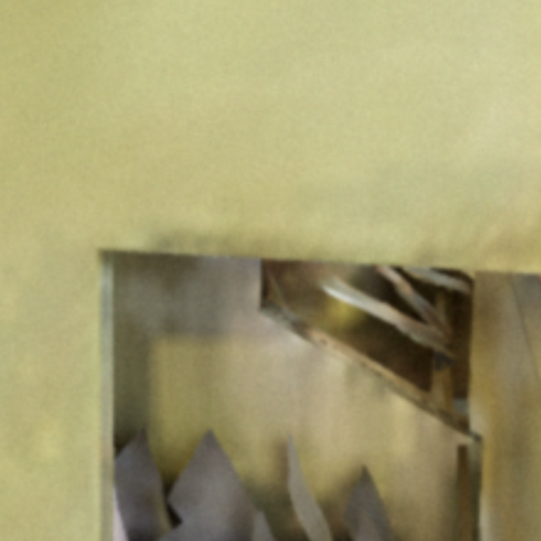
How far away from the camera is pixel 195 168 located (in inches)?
6.56

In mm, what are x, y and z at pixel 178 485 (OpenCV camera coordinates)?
(-22, 51, 305)

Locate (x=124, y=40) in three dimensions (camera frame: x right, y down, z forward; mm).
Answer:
(-19, -30, 164)

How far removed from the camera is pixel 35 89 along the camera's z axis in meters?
0.17

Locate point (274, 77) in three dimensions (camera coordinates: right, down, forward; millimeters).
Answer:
(0, -25, 162)

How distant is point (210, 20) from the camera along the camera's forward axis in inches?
6.38

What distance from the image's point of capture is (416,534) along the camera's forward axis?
34.0cm

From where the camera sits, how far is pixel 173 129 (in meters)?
0.17

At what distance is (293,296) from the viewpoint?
0.50 metres

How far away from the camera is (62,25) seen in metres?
0.17

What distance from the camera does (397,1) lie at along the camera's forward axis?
0.518ft

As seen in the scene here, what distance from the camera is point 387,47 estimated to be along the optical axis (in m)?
0.16
